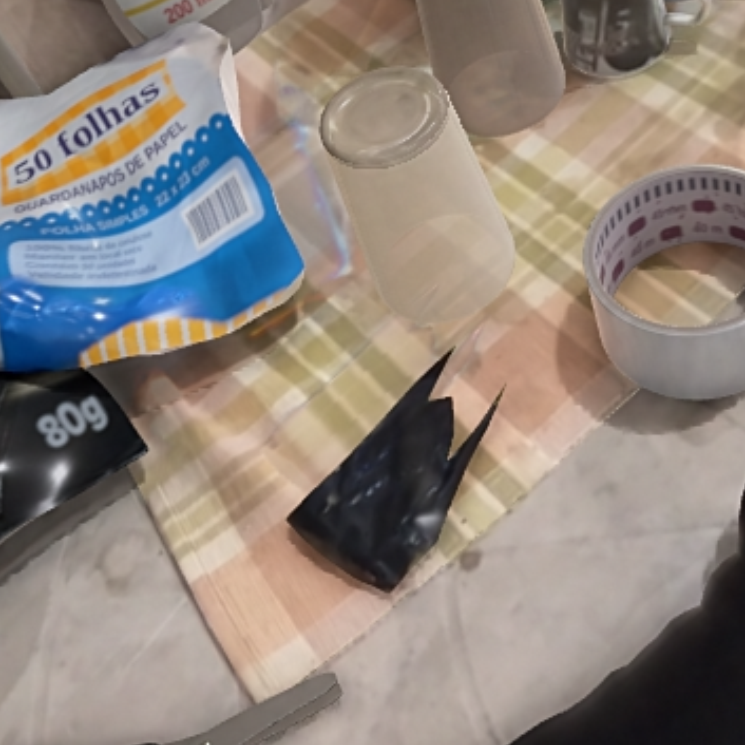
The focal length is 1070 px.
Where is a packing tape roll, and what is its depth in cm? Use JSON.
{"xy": [655, 224], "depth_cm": 47.3}
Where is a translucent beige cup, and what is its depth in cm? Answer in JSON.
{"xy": [446, 214], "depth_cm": 44.3}
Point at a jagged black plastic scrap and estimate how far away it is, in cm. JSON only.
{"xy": [385, 507], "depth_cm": 43.2}
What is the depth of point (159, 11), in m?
0.585
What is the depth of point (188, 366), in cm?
50.7
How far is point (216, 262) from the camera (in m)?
0.486
